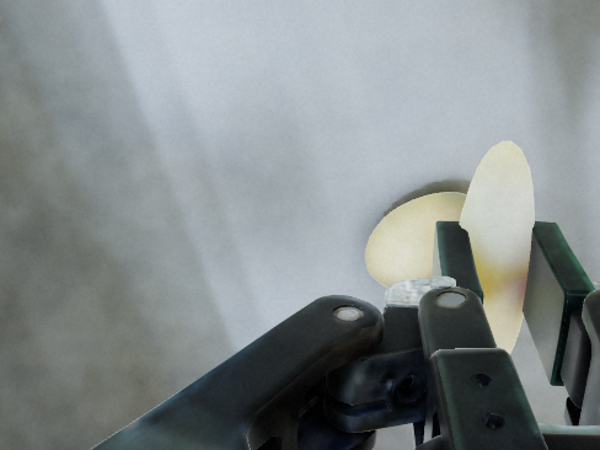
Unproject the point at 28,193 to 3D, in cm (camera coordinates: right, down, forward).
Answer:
(-10.4, -1.3, 29.0)

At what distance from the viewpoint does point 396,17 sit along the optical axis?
24.8 centimetres

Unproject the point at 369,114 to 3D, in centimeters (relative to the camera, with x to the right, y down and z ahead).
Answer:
(2.7, -4.2, 26.7)

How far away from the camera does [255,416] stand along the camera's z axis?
0.323ft

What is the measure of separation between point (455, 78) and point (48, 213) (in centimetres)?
16.9

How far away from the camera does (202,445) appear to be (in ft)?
0.300

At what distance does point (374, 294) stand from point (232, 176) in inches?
3.20

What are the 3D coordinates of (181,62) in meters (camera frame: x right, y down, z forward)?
(-0.042, -0.059, 0.260)

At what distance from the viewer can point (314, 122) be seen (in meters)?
0.269

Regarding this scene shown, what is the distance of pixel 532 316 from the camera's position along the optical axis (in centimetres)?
15.4

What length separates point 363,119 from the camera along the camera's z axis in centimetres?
26.8

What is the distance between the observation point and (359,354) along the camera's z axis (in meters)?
0.117

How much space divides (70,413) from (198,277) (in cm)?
10.1

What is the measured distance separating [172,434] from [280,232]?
0.666 feet

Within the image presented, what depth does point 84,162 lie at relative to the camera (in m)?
0.282

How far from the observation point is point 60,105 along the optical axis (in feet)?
0.889
